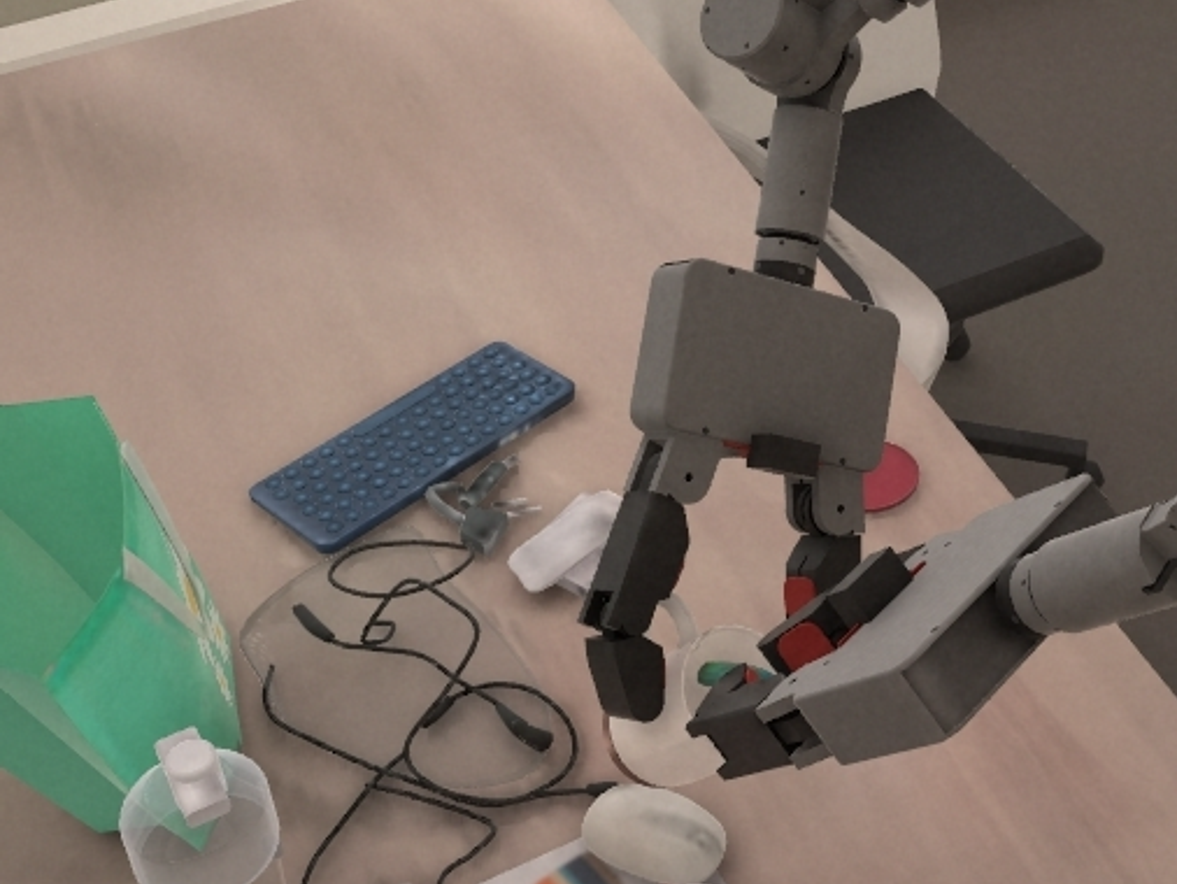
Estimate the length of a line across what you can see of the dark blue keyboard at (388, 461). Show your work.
True span ≈ 27.1 cm
Edges: (282, 525), (546, 367)
Span in the image = √((546 − 282)² + (525 − 367)²) = 308 px
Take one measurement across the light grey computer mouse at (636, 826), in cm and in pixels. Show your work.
True span ≈ 10.1 cm
Edges: (589, 807), (720, 860)
Span in the image = √((720 − 589)² + (860 − 807)²) = 141 px
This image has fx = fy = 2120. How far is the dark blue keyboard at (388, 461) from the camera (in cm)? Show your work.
Distance = focal length × true span / span in the image = 2120 × 27.1 / 308 = 186.5 cm
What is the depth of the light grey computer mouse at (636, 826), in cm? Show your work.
Distance = focal length × true span / span in the image = 2120 × 10.1 / 141 = 151.9 cm
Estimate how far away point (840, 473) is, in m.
1.42
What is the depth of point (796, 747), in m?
1.17
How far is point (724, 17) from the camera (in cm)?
139.0
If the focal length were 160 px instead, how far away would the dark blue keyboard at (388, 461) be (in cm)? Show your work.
Distance = focal length × true span / span in the image = 160 × 27.1 / 308 = 14.1 cm
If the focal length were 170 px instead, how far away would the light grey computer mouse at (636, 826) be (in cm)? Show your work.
Distance = focal length × true span / span in the image = 170 × 10.1 / 141 = 12.2 cm
